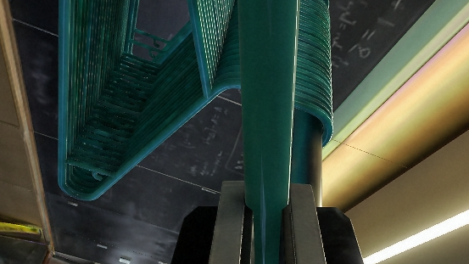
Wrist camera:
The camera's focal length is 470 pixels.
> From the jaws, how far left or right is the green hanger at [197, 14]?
left by 1.8 in
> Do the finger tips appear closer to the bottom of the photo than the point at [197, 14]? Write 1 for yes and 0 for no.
1
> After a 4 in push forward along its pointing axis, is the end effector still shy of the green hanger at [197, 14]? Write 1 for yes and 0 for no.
1
